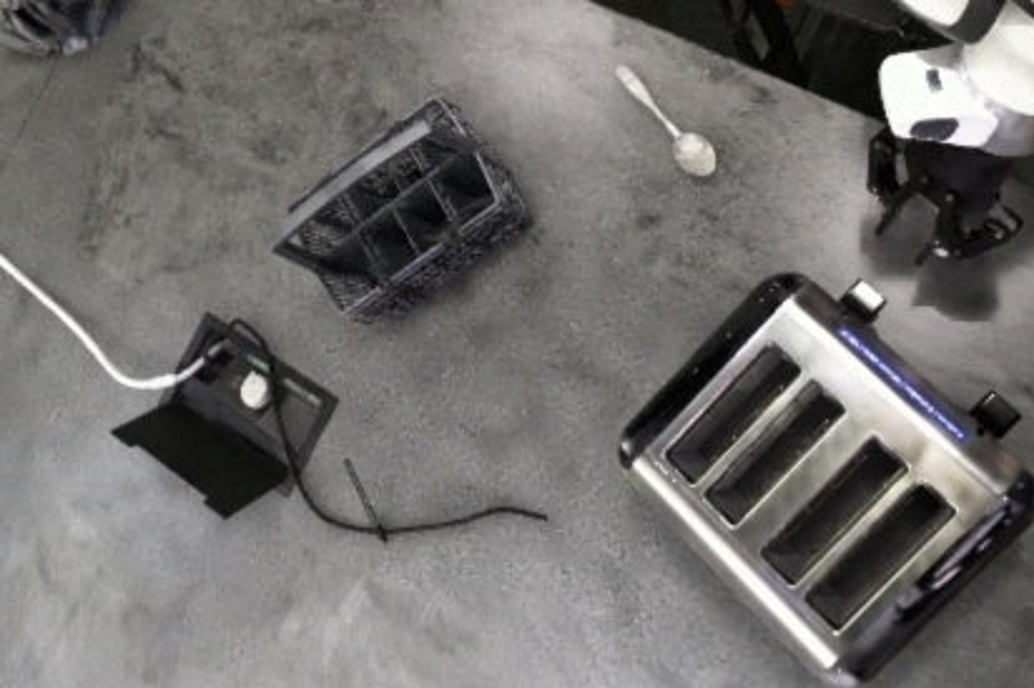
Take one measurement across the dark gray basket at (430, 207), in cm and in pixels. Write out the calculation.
True size: about 24.0 cm
Edges: (321, 283), (494, 150)
Size in the image = sqrt((494 - 321)^2 + (283 - 150)^2) = 218 px
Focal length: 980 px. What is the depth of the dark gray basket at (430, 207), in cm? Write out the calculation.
Depth = focal length * true size / size in the image = 980 * 24.0 / 218 = 107.9 cm
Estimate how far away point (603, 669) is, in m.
1.019
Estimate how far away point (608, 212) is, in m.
1.096
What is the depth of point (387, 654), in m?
1.099
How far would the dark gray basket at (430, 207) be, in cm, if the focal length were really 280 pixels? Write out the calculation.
Depth = focal length * true size / size in the image = 280 * 24.0 / 218 = 30.8 cm
